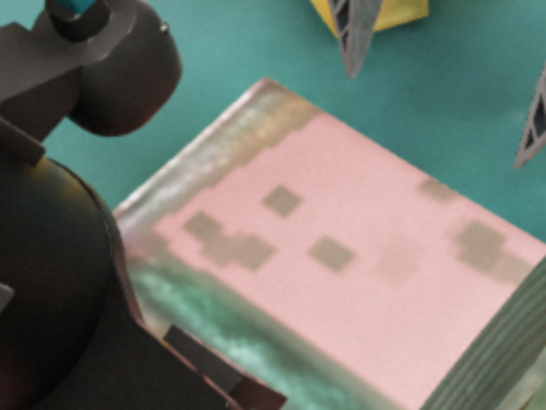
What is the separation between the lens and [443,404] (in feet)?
1.490

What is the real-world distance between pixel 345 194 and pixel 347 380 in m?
0.070

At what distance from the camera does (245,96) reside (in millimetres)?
511

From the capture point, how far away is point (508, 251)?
46.5 centimetres

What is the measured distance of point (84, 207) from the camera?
32.8 centimetres

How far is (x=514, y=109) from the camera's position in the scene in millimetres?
691

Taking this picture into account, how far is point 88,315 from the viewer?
12.69 inches

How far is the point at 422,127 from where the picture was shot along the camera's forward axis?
687 millimetres

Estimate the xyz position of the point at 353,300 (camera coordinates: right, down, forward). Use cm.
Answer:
(2.6, 3.0, 45.8)

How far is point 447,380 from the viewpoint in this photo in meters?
0.448

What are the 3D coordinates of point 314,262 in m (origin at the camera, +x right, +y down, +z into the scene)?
(0.014, 0.018, 0.467)

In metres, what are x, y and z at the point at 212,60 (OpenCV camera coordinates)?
(-0.030, -0.073, 0.724)

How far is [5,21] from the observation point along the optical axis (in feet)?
2.463
